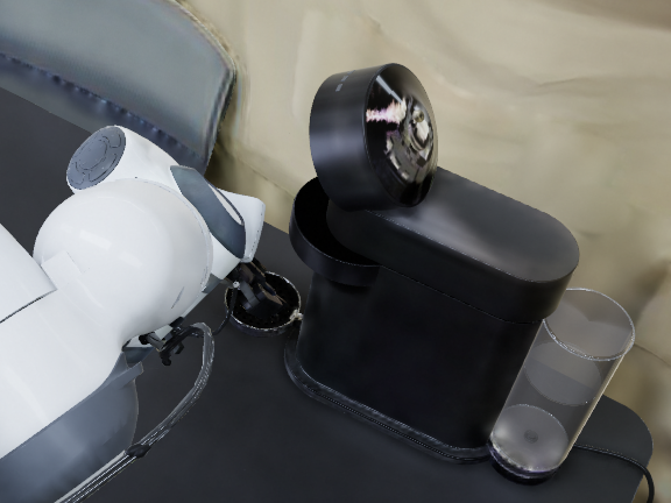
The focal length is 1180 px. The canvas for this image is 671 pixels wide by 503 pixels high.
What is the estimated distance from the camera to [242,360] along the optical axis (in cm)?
136.1

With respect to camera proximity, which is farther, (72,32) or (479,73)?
(72,32)

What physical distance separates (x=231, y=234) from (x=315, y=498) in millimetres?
347

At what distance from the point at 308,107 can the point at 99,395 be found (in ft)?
3.017

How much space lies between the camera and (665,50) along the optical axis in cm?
124.3

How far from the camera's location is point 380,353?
4.136ft

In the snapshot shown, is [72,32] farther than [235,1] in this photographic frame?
Yes

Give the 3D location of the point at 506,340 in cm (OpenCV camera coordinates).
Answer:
(16.9, 8.8, 117.4)

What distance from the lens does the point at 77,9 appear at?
68.27 inches

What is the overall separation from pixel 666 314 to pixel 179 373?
64.7 cm

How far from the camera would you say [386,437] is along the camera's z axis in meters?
1.321

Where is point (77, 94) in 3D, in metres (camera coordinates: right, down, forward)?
(-0.389, -0.236, 1.764)

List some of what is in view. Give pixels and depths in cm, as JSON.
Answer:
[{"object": "black coffee machine", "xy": [388, 234], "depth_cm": 114.6}, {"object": "black cable", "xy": [598, 451], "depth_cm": 134.3}]

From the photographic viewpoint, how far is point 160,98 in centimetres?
171.0

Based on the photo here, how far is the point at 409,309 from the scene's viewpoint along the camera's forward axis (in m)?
1.199

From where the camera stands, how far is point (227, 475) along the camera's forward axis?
1251mm

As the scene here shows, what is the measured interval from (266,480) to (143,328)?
1.757ft

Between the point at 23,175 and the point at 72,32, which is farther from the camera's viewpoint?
the point at 72,32
